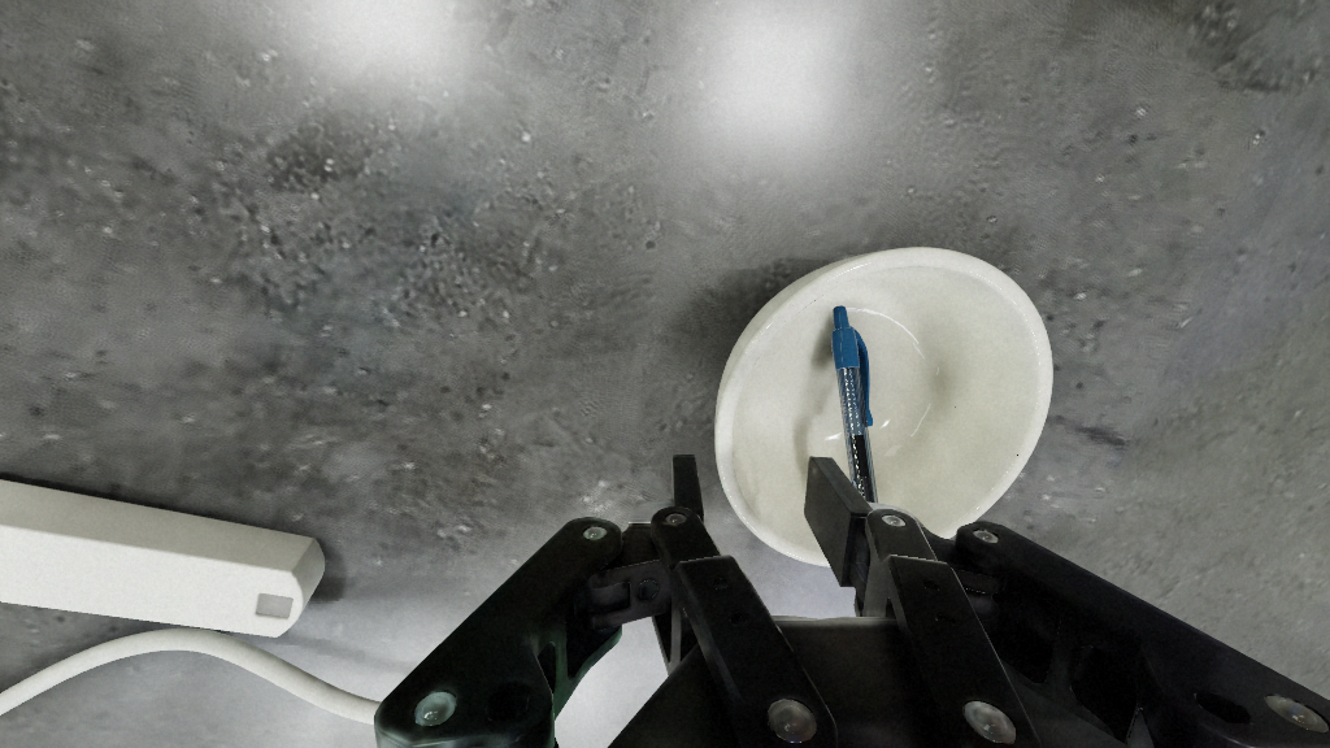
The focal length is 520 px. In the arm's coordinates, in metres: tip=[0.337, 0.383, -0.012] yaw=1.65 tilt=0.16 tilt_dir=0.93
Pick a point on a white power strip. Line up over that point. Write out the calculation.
White power strip: pixel (111, 575)
Spot straight below the gripper: (732, 448)
Error right in the image ≈ -0.246 m
Error up in the image ≈ -0.063 m
Image right, in the arm's axes = (cos(yaw), sin(yaw)) = (cos(1.65), sin(1.65)) = (-0.079, 0.997)
Image up, in the arm's axes = (-sin(yaw), cos(yaw)) = (-0.997, -0.079)
Move = error right × image right + error up × image up = -0.246 × (-0.079, 0.997) + (-0.063) × (-0.997, -0.079) = (0.082, -0.240) m
New position = tip + move = (0.337, 0.383) + (0.082, -0.240) = (0.419, 0.143) m
Distance to move = √(0.082² + (-0.240)²) = 0.254 m
Lined up before moving (within 0.02 m)? 0.254 ≥ 0.02, so no
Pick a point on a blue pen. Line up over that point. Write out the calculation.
Blue pen: pixel (848, 336)
Spot straight below the gripper: (732, 448)
Error right in the image ≈ 0.060 m
Error up in the image ≈ 0.029 m
Image right, in the arm's axes = (cos(yaw), sin(yaw)) = (cos(1.65), sin(1.65)) = (-0.079, 0.997)
Image up, in the arm's axes = (-sin(yaw), cos(yaw)) = (-0.997, -0.079)
Move = error right × image right + error up × image up = 0.060 × (-0.079, 0.997) + 0.029 × (-0.997, -0.079) = (-0.034, 0.058) m
New position = tip + move = (0.337, 0.383) + (-0.034, 0.058) = (0.303, 0.441) m
Distance to move = √((-0.034)² + 0.058²) = 0.067 m
Lined up before moving (within 0.02 m)? 0.067 ≥ 0.02, so no
